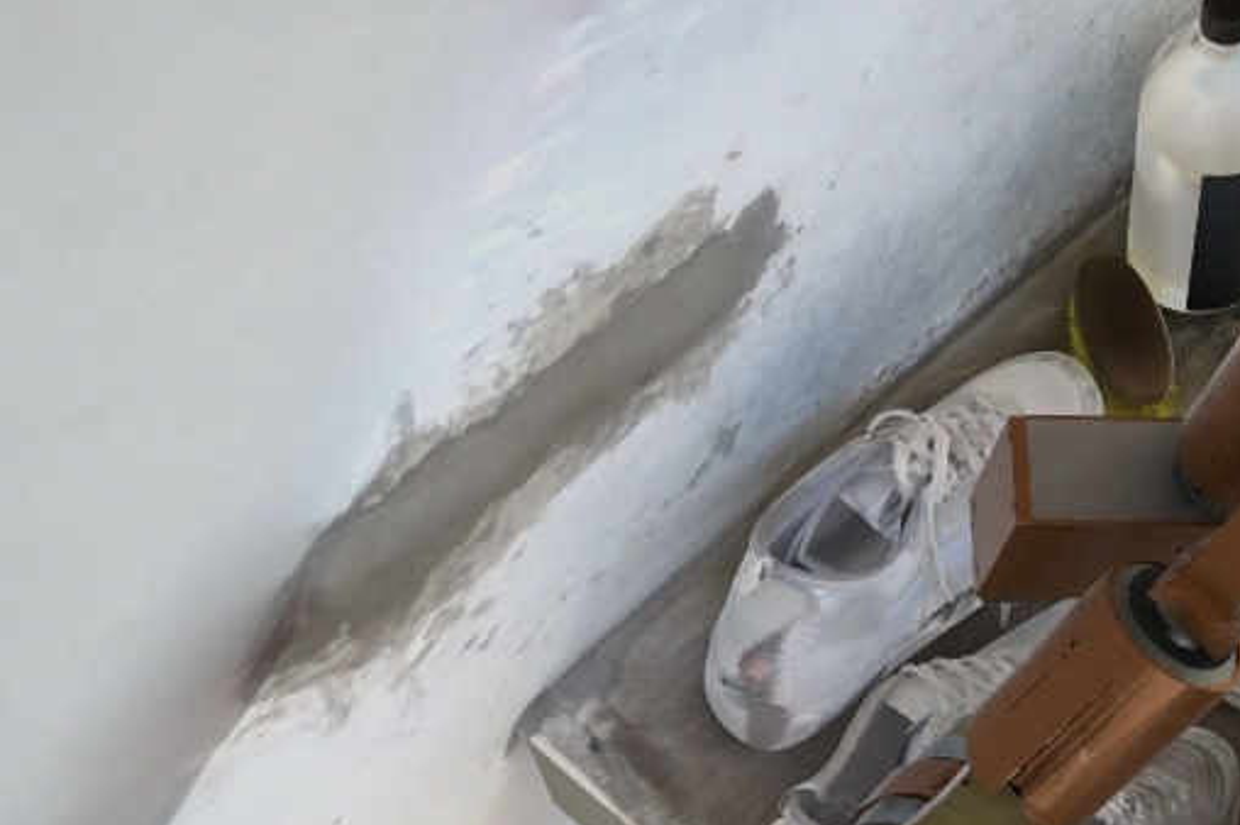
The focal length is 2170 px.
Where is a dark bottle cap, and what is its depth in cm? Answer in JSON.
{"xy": [1224, 15], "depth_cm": 124.8}
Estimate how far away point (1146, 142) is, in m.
1.334
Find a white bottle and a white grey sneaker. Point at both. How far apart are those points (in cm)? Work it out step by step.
White bottle: pixel (1209, 96), depth ≈ 127.8 cm
White grey sneaker: pixel (843, 594), depth ≈ 122.5 cm
Gap in the image plane ≈ 36.5 cm
Depth gap = 127.8 - 122.5 = 5.3 cm
Total distance = sqrt(gap in the image plane^2 + depth gap^2) = sqrt(36.5^2 + 5.3^2) = 36.9 cm
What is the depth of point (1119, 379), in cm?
137.6
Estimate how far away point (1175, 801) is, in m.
1.235
